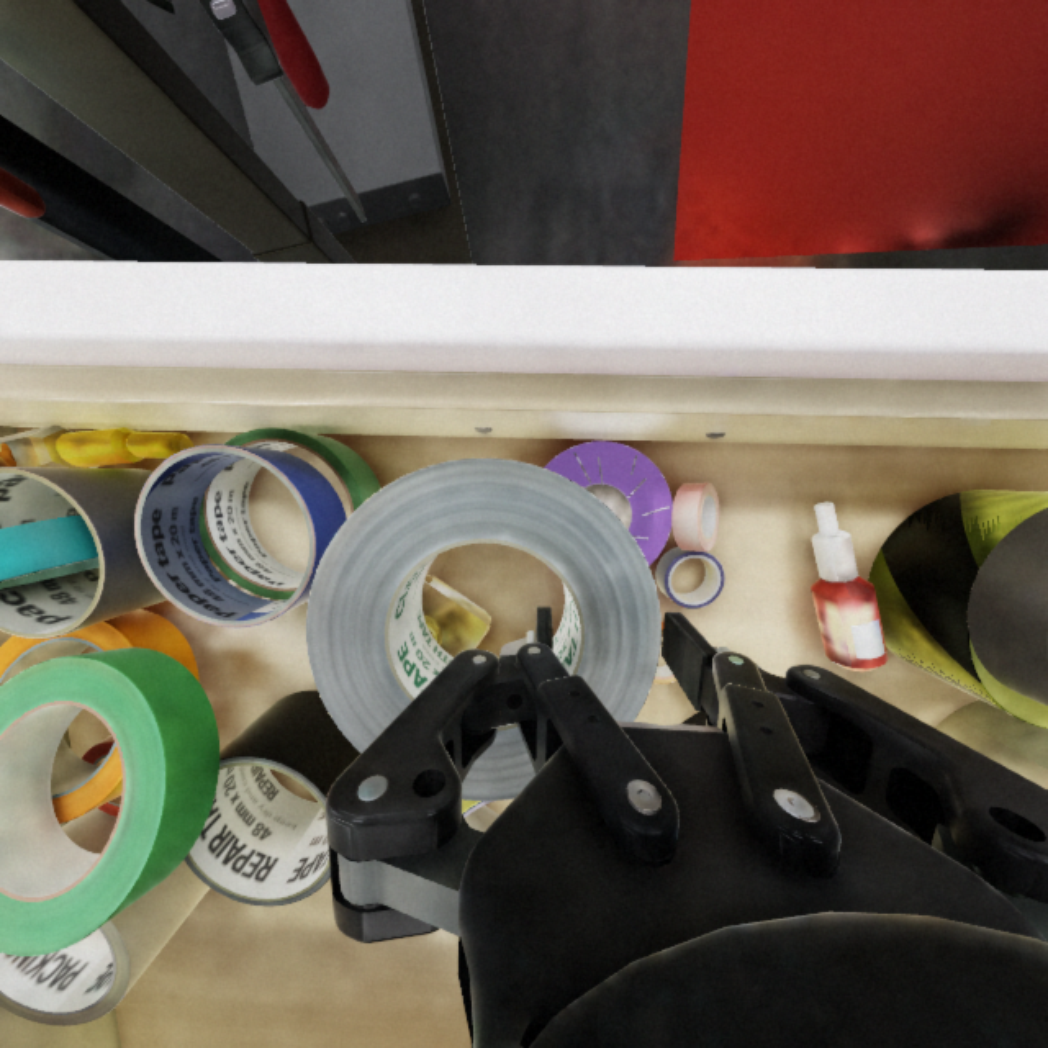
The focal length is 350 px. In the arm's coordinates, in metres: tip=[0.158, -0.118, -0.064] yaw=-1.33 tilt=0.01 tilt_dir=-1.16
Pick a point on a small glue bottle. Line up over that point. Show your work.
Small glue bottle: at (840, 631)
Going straight down, the gripper lands at: (596, 608)
Error right in the picture ≈ 0.129 m
Error up in the picture ≈ -0.010 m
Picture right, in the arm's axes = (cos(yaw), sin(yaw)) = (cos(-1.33), sin(-1.33)) = (0.238, -0.971)
Picture up, in the arm's axes = (-sin(yaw), cos(yaw)) = (0.971, 0.238)
Move = error right × picture right + error up × picture up = 0.129 × (0.238, -0.971) + (-0.010) × (0.971, 0.238) = (0.021, -0.128) m
New position = tip + move = (0.158, -0.118) + (0.021, -0.128) = (0.179, -0.246) m
Length of the move = √(0.021² + (-0.128)²) = 0.130 m
Lined up before the move (within 0.02 m)? 0.130 ≥ 0.02, so no
